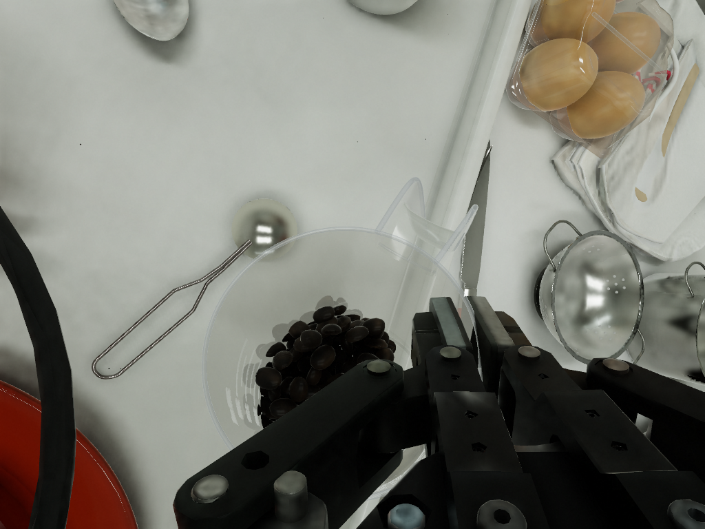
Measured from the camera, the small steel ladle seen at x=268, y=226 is 11.8 in away.
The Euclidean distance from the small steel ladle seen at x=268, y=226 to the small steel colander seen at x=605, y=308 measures 11.0 in.
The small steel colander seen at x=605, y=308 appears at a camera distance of 15.8 in.
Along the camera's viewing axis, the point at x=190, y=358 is 11.2 in out.
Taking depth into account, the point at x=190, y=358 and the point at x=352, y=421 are 8.1 in apart.
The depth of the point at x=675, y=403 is 4.1 in.
